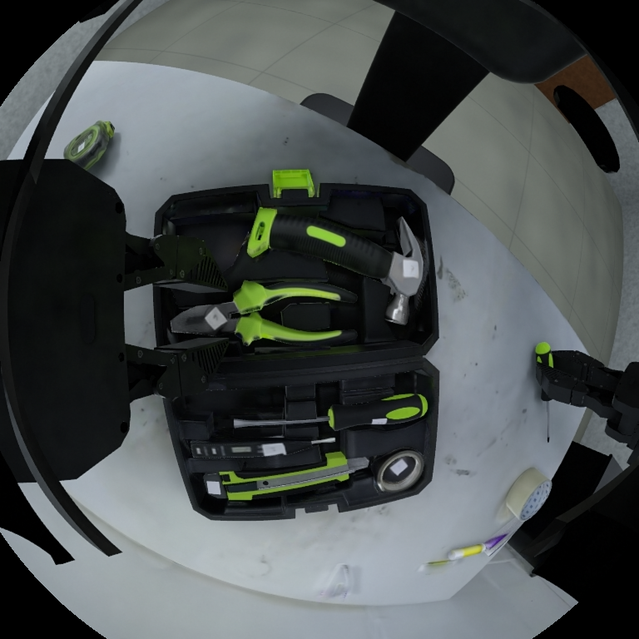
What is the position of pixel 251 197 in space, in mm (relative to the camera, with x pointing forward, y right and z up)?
(205, -58, 104)

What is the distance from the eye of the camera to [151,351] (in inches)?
3.93

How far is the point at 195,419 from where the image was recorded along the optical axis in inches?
7.95

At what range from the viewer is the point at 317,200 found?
0.20m

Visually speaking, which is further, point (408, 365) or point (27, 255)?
point (408, 365)

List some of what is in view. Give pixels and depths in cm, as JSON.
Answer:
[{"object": "beige tape roll", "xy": [534, 494], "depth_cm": 29.4}, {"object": "black voltage tester", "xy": [287, 447], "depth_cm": 20.8}, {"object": "green handled pliers", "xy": [215, 314], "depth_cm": 19.9}]

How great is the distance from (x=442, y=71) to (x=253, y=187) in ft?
1.07

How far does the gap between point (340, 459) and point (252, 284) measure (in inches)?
6.87

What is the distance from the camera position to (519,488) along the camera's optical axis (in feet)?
0.92

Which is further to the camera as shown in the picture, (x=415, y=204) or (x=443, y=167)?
(x=443, y=167)

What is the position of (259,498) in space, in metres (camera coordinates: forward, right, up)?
(0.221, -0.061, -0.182)

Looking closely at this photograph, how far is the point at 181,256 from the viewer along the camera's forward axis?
12.8cm

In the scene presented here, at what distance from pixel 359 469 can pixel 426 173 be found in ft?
2.72

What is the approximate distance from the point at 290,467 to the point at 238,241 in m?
0.21

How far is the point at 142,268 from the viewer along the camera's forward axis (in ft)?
0.35

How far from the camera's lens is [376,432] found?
8.86 inches

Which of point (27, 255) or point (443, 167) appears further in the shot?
point (443, 167)

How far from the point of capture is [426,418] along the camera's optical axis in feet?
0.76
